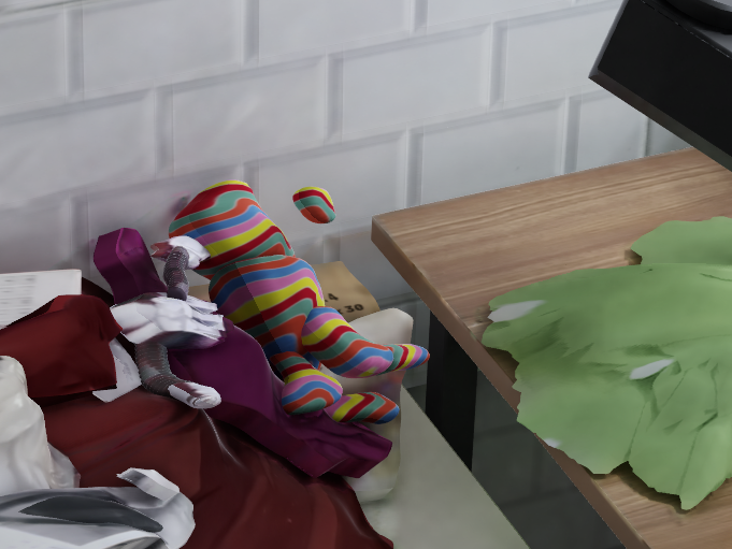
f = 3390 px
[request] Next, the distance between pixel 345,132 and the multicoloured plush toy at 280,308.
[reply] 0.23m
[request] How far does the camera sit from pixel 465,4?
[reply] 2.92m
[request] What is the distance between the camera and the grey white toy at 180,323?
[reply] 2.70m
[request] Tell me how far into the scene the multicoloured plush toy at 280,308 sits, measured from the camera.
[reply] 2.77m
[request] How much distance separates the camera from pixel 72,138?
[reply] 2.82m
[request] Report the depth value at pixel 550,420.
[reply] 2.67m
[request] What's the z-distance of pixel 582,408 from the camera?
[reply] 2.66m
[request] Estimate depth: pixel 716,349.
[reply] 2.66m
